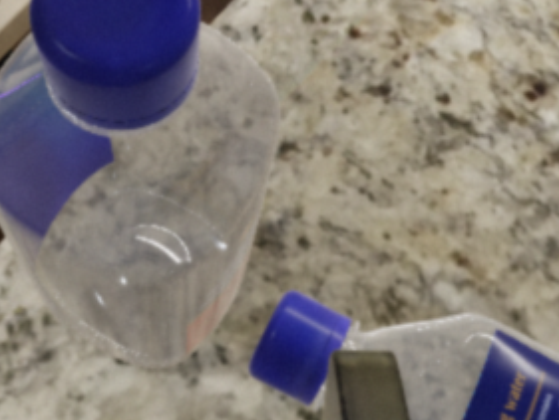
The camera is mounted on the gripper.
Which sits closer to the camera, the water bottle at (172, 215) or the spot at pixel (556, 389), in this frame?
the water bottle at (172, 215)
distance from camera to the spot at pixel (476, 243)?
13.5 in
depth of the spot at pixel (34, 375)
12.3 in
